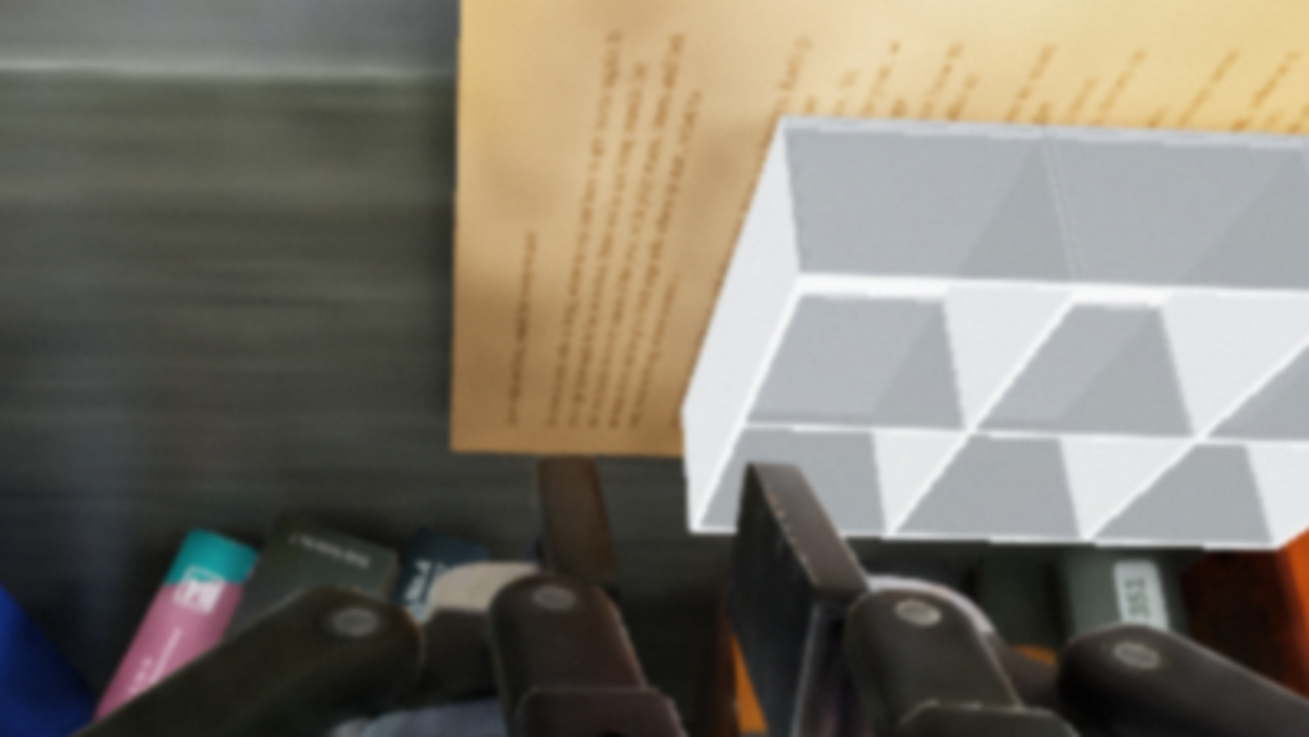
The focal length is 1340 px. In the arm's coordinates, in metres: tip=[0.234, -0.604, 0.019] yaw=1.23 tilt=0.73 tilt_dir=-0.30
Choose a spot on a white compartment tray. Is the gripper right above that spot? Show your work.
White compartment tray: pixel (1271, 291)
Going straight down, the gripper lands at: (633, 134)
Error right in the picture ≈ 0.085 m
Error up in the picture ≈ 0.008 m (as if seen from straight overhead; perspective puts the point's pixel below the landing spot)
Picture right, in the arm's axes = (cos(yaw), sin(yaw)) = (cos(1.23), sin(1.23)) = (0.334, 0.942)
Picture up, in the arm's axes = (-sin(yaw), cos(yaw)) = (-0.942, 0.334)
Move = error right × picture right + error up × picture up = 0.085 × (0.334, 0.942) + 0.008 × (-0.942, 0.334) = (0.021, 0.083) m
Goal = tip + move = (0.234, -0.604) + (0.021, 0.083) = (0.255, -0.521) m
Distance to move = √(0.021² + 0.083²) = 0.086 m
Lined up (within 0.02 m)? 0.086 ≥ 0.02, so no
